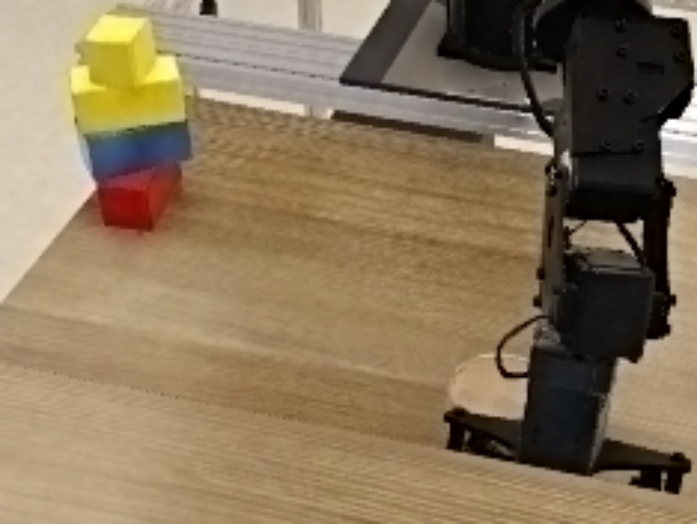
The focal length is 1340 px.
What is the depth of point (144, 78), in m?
0.759
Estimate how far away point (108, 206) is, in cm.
79.3
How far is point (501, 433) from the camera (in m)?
0.542
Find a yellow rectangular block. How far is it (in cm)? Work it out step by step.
Position in the image: (126, 108)
Edge pixels: (71, 101), (181, 87)
Size in the image = sqrt((181 - 71)^2 + (101 - 87)^2) = 111 px
True size: about 6.1 cm
Distance = focal length * true size / size in the image = 1340 * 6.1 / 111 = 73.6 cm
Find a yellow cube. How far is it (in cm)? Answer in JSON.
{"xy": [132, 43], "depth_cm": 73.7}
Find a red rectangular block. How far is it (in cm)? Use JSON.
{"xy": [138, 203], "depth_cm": 78.7}
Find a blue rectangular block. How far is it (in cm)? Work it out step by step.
Position in the image: (117, 162)
Edge pixels: (83, 157), (190, 139)
Size in the image = sqrt((190 - 83)^2 + (157 - 139)^2) = 109 px
True size: about 6.3 cm
Distance = focal length * true size / size in the image = 1340 * 6.3 / 109 = 77.4 cm
